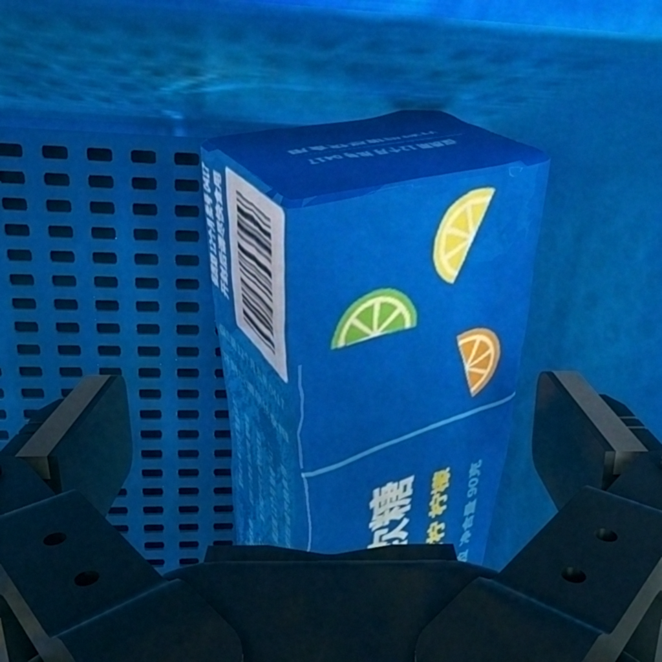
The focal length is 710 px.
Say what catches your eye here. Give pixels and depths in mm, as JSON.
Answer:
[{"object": "blue box", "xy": [401, 409], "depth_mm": 154}]

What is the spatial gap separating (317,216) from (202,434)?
5.26 inches

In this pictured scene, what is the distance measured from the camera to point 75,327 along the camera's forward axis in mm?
221

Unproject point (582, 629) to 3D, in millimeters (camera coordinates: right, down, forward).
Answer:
(22, 26, 62)

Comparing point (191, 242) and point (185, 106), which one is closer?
point (185, 106)

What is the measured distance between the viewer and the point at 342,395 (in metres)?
0.142

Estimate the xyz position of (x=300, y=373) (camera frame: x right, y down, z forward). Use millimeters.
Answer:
(-6, 8, 135)

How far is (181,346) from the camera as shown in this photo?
0.228 metres

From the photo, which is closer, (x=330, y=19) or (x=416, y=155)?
(x=330, y=19)

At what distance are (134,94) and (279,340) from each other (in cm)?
7.4

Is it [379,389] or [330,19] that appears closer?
[330,19]

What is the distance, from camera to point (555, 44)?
11.2cm

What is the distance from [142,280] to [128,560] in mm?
152

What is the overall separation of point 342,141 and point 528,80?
0.039 metres

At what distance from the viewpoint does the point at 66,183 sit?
0.204 metres

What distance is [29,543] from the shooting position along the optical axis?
0.078 m

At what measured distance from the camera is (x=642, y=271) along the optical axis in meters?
0.157

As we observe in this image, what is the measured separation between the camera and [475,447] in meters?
0.176
